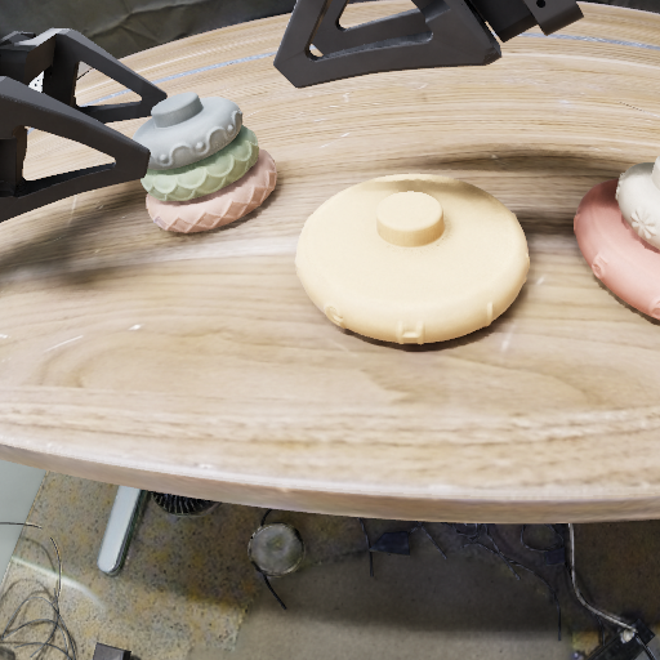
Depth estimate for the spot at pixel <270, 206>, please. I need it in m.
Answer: Roughly 0.235 m from the viewpoint.
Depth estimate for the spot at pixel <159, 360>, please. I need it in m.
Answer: Roughly 0.176 m from the viewpoint.
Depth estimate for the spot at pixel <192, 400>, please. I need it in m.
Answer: Roughly 0.161 m from the viewpoint.
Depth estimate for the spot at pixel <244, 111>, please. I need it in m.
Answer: Roughly 0.339 m from the viewpoint.
